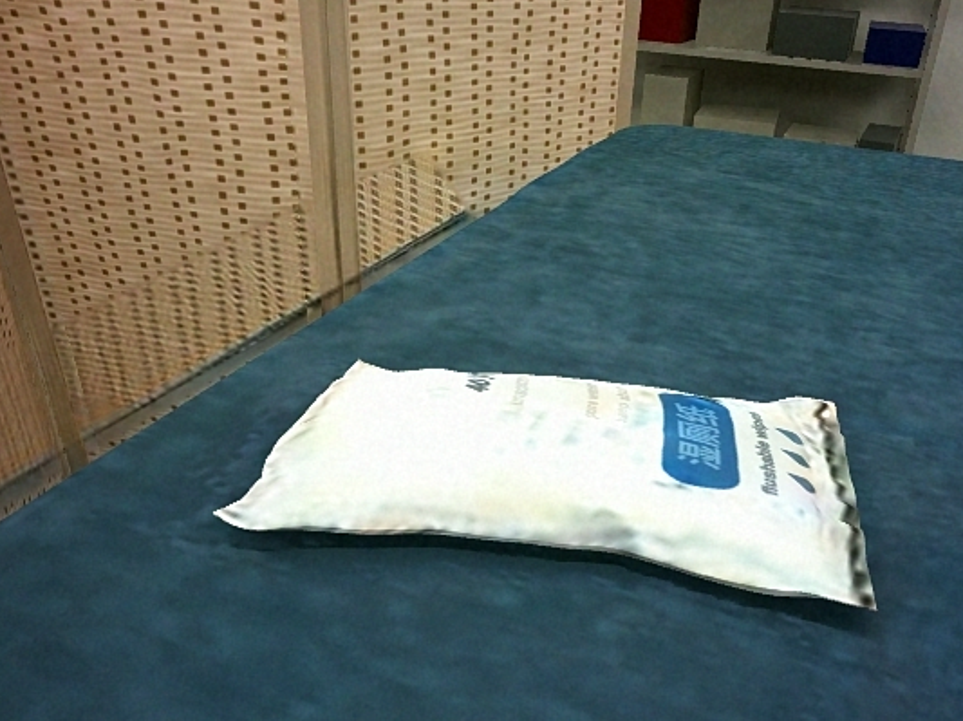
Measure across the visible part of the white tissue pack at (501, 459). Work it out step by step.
Actual span ≈ 18.9 cm
Endpoints: (287, 432), (856, 506)
Span in pixels = √((856 - 287)² + (506 - 432)²) = 574 px
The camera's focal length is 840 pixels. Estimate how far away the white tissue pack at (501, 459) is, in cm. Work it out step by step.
Depth = focal length × actual span / span in pixels = 840 × 18.9 / 574 = 27.7 cm
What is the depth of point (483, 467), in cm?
26.2
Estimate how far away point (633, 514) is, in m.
0.250
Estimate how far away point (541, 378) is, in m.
0.318
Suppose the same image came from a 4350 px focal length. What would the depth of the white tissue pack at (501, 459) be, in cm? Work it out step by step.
Depth = focal length × actual span / span in pixels = 4350 × 18.9 / 574 = 143.2 cm
